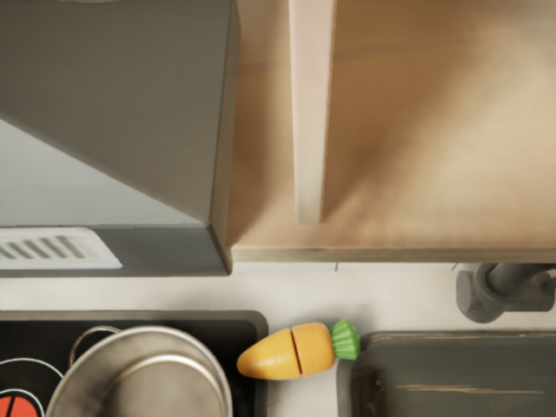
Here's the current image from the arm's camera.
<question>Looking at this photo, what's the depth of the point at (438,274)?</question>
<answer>391 mm</answer>
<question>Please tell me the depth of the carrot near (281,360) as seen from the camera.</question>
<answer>329 mm</answer>
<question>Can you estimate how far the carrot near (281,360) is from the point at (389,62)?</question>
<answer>240 mm</answer>
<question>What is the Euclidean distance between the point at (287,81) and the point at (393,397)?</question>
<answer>337 mm</answer>
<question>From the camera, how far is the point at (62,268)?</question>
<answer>122 mm</answer>
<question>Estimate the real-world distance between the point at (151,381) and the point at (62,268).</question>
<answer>264 mm</answer>
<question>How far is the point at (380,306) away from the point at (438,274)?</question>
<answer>58 mm</answer>
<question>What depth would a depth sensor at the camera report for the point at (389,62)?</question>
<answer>149 mm</answer>
